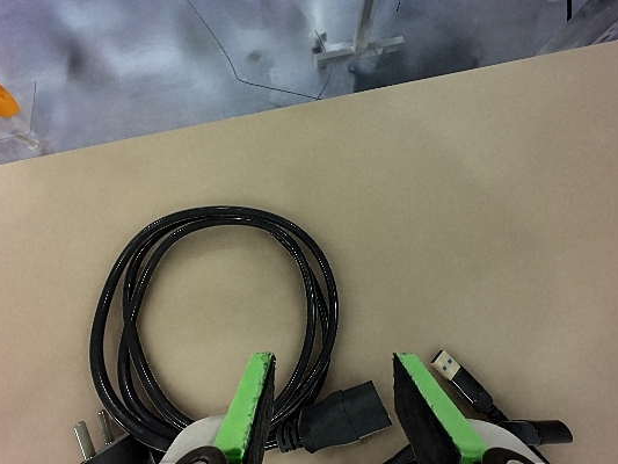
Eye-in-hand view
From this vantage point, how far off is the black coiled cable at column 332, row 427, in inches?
4.8 in
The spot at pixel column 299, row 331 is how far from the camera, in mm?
155 mm
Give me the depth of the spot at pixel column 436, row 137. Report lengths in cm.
19.6 cm
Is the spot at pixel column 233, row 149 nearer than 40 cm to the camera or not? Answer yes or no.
yes
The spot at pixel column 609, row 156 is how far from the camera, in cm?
19.1 cm
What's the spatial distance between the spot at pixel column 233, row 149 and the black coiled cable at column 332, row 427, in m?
0.206 m
